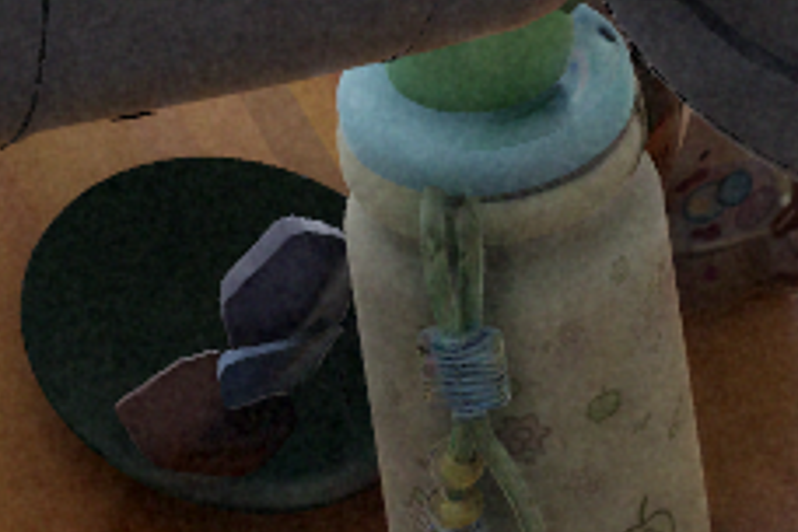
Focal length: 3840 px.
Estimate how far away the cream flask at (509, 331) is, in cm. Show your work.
Actual size ≈ 7.7 cm
Opposite edges: (364, 353), (678, 306)
Apparent size = √((678 - 364)² + (353 - 306)²) = 317 px
Depth = focal length · actual size / apparent size = 3840 · 7.7 / 317 = 93.3 cm
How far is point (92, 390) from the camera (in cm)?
106.3
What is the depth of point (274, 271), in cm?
98.0
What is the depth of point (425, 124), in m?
0.88
